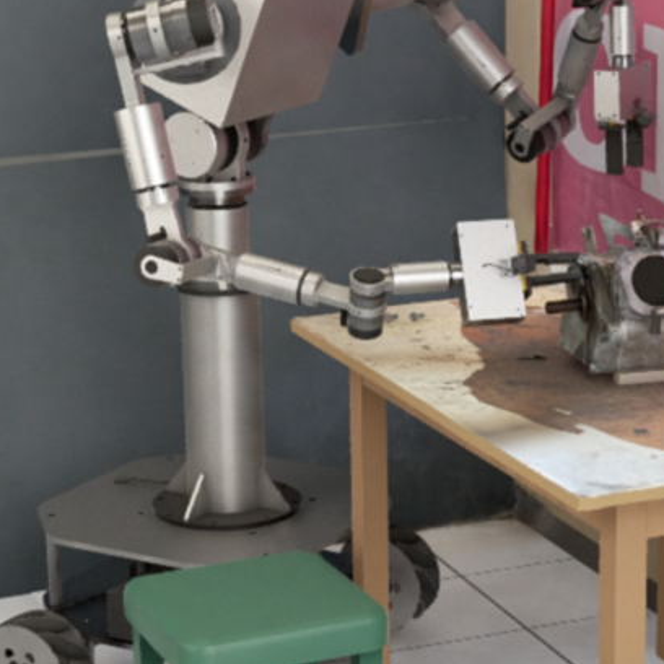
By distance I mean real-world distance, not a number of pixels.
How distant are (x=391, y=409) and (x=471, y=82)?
66.6cm

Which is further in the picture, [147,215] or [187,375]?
[187,375]

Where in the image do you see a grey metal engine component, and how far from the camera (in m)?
(588, 344), 3.425 m

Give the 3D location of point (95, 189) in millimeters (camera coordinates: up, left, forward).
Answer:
(261, 434, 4402)

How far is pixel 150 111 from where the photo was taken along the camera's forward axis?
3351mm

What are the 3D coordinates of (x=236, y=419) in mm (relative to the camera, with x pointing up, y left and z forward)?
(-142, 155, 3903)

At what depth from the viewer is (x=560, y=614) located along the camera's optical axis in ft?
14.264

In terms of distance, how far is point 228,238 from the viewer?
3841 millimetres

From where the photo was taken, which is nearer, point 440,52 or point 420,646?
point 420,646

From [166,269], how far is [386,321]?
544 mm

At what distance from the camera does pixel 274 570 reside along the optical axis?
3.385 metres

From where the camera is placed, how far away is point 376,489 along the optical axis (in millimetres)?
3806

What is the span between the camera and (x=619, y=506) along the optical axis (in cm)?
300.7

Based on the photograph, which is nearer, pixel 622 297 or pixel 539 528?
pixel 622 297

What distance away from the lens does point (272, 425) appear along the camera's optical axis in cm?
464.1

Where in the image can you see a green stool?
(298, 588)

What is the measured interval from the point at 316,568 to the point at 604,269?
592mm

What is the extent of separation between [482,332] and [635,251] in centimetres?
42.0

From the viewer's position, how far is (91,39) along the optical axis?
4.400 meters
